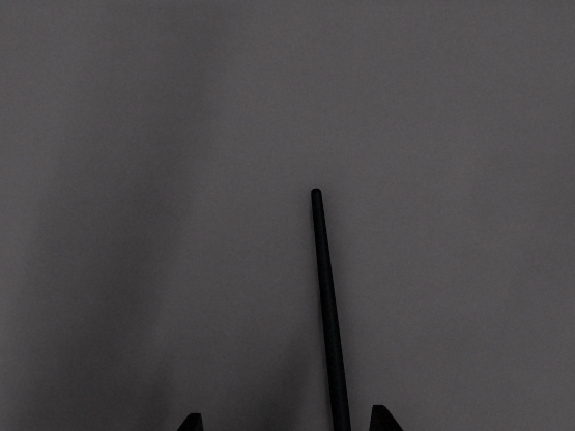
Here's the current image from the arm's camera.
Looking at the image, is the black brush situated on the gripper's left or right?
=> right
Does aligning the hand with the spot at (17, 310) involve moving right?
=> no
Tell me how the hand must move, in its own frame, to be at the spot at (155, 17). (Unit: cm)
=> 5.0 centimetres left, then 9.4 centimetres up, then 10.9 centimetres forward
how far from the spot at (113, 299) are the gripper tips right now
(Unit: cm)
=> ~9.0 centimetres
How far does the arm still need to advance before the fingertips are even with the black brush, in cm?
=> ~5.4 centimetres
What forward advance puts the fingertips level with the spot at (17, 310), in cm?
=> ~5.7 centimetres
